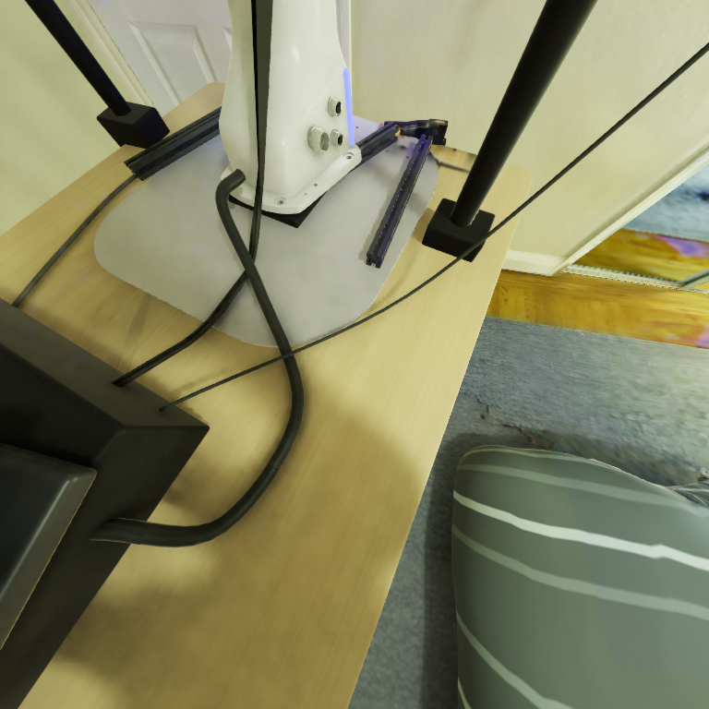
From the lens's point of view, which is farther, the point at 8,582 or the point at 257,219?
the point at 257,219

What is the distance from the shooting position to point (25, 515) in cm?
10.7

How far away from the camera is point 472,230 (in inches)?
10.36

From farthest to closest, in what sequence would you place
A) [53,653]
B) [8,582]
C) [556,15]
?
[53,653]
[556,15]
[8,582]

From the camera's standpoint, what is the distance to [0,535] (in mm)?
104

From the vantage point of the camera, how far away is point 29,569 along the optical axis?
10.4 cm

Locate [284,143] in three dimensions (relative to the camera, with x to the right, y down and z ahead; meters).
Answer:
(-0.081, -0.246, 0.241)

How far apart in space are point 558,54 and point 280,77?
0.250 meters

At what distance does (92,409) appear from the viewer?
0.457 ft

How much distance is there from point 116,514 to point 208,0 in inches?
52.50

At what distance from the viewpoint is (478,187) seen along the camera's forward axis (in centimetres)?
22.2

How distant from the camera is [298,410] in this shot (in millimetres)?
212

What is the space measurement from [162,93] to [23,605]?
5.133ft

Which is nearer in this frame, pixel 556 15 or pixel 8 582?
pixel 8 582

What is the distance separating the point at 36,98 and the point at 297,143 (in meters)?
1.188

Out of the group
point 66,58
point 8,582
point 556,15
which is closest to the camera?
point 8,582

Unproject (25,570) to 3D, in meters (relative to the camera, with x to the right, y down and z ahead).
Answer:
(-0.163, 0.107, 0.103)

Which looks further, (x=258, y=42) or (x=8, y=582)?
(x=258, y=42)

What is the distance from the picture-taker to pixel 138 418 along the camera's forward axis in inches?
6.14

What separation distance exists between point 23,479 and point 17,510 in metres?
0.014

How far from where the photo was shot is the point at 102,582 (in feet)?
0.568

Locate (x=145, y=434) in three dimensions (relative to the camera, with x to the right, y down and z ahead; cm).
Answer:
(-15.2, 5.8, 15.0)

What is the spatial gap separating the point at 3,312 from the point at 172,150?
1.070 ft
